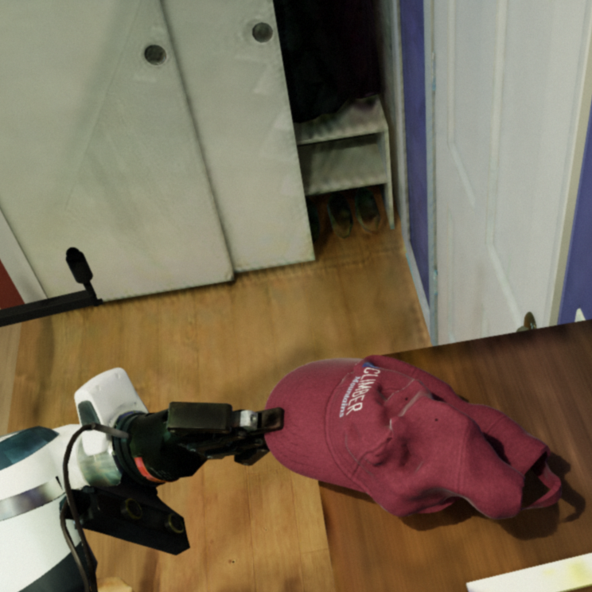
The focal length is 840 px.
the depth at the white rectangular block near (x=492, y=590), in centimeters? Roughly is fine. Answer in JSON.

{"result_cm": 73}

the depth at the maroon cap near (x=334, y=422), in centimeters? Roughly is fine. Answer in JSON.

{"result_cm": 76}

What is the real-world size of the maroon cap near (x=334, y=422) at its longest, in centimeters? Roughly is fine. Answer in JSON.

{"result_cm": 29}

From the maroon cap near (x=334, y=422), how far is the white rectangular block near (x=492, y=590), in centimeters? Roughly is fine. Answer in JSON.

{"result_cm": 20}

